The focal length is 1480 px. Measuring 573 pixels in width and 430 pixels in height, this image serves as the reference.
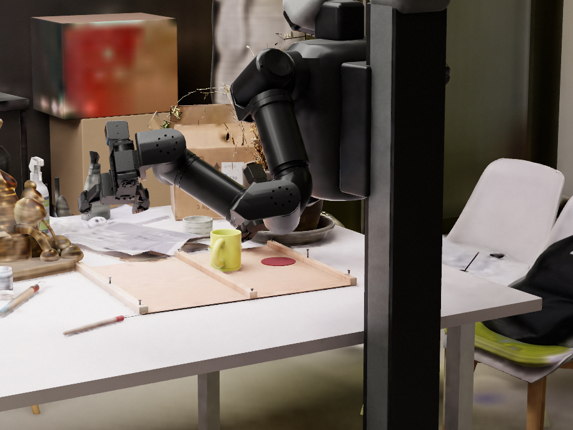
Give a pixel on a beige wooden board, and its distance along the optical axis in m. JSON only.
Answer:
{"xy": [154, 284], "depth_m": 3.634}

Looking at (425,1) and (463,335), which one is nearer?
(425,1)

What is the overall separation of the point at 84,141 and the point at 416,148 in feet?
9.103

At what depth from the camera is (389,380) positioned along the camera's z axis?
3154 millimetres

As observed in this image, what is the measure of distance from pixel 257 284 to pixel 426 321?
0.588 m

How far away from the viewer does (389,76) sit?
3021mm

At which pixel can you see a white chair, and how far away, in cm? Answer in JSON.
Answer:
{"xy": [491, 219], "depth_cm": 489.9}

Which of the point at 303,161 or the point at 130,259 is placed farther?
the point at 130,259

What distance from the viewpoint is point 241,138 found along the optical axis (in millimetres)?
4355

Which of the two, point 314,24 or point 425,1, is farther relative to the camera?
point 314,24

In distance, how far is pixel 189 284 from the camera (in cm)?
363.5

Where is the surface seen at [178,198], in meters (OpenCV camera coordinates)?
(-0.317, -0.050, 4.339)

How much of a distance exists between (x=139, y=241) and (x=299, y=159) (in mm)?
1155

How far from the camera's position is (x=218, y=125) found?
4.374 m

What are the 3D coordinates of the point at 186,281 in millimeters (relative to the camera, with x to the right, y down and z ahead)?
(-247, 164, 3664)

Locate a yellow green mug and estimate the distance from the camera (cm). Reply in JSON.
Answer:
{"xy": [221, 248], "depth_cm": 373.9}

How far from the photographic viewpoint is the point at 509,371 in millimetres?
4032

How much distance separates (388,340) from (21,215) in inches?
44.26

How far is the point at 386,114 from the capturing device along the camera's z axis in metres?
3.044

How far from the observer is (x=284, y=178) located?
2.985 metres
